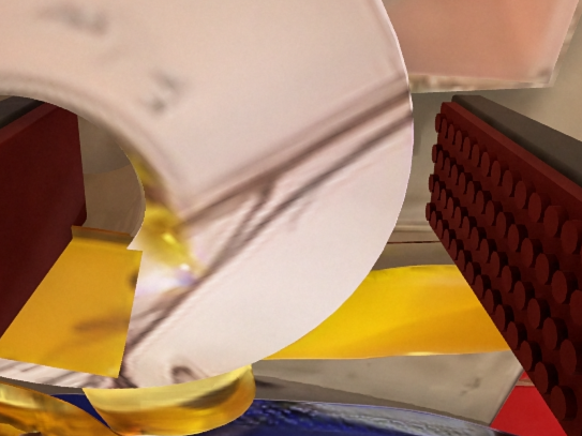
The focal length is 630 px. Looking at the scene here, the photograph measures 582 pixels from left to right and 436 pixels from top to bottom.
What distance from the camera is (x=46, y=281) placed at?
10.1cm

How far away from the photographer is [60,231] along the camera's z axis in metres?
0.093

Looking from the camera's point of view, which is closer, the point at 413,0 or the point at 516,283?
the point at 516,283

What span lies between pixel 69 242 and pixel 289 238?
3.5 cm

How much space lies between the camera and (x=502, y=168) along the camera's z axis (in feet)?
0.244

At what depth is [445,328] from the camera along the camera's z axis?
14.5cm

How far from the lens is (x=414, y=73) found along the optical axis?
0.360ft

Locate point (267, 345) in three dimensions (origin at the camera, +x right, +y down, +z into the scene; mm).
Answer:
(-4, 24, 118)

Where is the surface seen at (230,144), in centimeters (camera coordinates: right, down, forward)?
(-0.8, -1.0, 8.6)

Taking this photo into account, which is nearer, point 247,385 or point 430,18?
point 430,18

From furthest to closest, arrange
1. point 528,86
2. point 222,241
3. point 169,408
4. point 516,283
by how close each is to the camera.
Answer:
point 169,408 → point 528,86 → point 222,241 → point 516,283

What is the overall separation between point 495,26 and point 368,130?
3.6 cm

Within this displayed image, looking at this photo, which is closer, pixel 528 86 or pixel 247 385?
pixel 528 86

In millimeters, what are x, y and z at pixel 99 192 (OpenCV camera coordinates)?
(-37, -5, 120)

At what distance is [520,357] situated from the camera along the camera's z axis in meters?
0.068

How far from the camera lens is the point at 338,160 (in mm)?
88

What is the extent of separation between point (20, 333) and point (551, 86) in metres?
0.106

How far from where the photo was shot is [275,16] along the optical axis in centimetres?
7.3

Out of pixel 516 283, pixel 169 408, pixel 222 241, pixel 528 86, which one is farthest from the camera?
pixel 169 408

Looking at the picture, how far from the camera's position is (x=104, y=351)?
104 millimetres

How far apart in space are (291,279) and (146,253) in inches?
0.95

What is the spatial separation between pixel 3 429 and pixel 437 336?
98mm

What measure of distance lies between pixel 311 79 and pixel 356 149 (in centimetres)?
1.3
